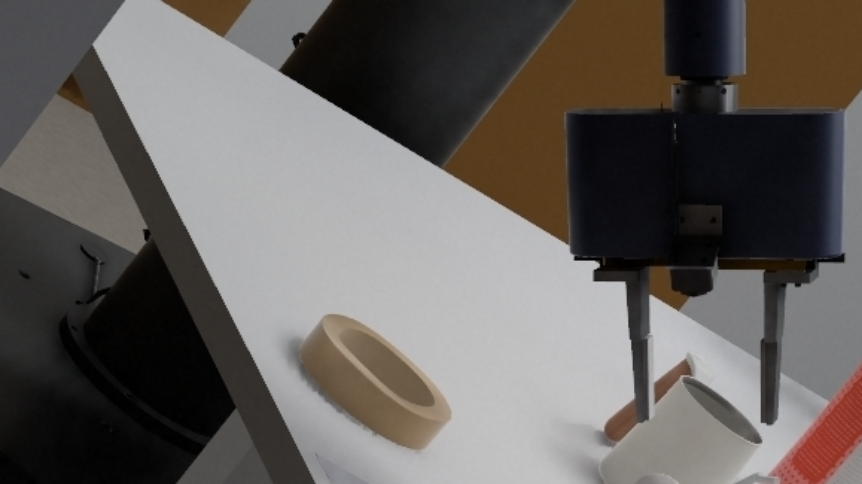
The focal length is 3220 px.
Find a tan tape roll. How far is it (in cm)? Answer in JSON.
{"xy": [371, 364], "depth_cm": 201.4}
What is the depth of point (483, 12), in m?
2.607
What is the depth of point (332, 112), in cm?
252.5
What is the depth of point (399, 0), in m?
2.614
